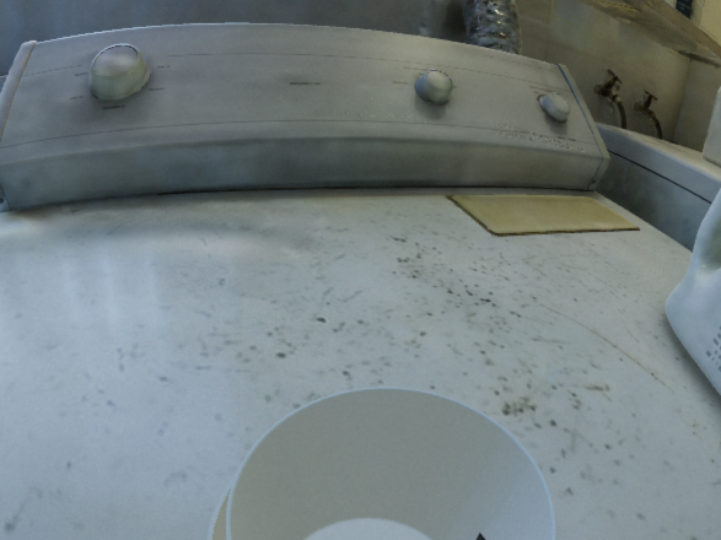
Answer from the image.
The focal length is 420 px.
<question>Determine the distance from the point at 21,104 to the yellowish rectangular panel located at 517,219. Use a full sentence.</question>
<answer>The 3D distance between the point at 21,104 and the yellowish rectangular panel located at 517,219 comes to 19.8 inches.</answer>
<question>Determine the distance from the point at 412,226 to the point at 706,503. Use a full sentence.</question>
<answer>The 3D distance between the point at 412,226 and the point at 706,503 comes to 11.4 inches.</answer>
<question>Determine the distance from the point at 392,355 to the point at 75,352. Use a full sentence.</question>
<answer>The 3D distance between the point at 392,355 and the point at 75,352 comes to 6.4 inches.</answer>
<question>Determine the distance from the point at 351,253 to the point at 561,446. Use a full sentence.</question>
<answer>The 3D distance between the point at 351,253 and the point at 561,446 comes to 7.5 inches.</answer>
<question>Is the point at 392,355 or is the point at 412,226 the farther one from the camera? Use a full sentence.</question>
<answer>Comparing how far the point at 392,355 and the point at 412,226 are from the camera, the farther is the point at 412,226.</answer>
